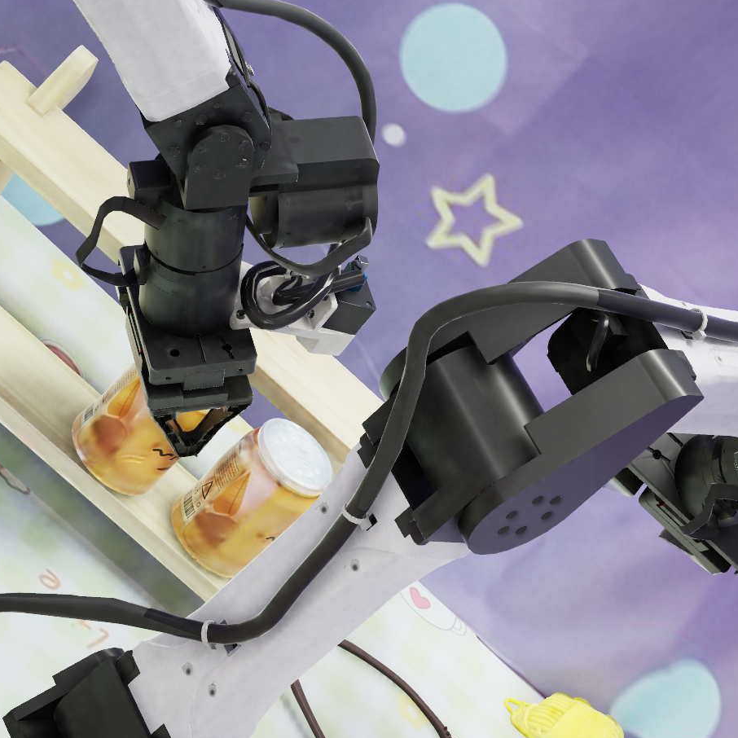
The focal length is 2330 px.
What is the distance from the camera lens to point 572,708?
1677 mm

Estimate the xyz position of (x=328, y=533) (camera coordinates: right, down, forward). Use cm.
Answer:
(-1.9, 7.6, 107.5)

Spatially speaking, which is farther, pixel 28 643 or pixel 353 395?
pixel 353 395

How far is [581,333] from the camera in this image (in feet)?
3.502

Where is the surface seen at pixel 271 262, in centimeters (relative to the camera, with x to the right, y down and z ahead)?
(-5.7, -6.3, 137.3)

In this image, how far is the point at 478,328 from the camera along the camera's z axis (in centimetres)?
105.9

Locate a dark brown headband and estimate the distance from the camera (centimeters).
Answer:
(444, 735), 159.9 centimeters

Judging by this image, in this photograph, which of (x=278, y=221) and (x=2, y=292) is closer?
(x=278, y=221)

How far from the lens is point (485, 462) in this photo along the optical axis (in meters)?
1.037

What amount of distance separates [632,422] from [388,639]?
647 millimetres

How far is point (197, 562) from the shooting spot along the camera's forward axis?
57.53 inches

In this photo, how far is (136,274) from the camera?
1.345 m

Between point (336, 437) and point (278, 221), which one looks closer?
point (278, 221)

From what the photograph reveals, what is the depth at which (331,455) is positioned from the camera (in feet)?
4.934

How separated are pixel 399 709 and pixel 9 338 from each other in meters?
0.372

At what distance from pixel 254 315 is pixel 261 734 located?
11.32 inches

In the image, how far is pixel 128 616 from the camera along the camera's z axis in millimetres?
1128

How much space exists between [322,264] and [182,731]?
30.4 cm
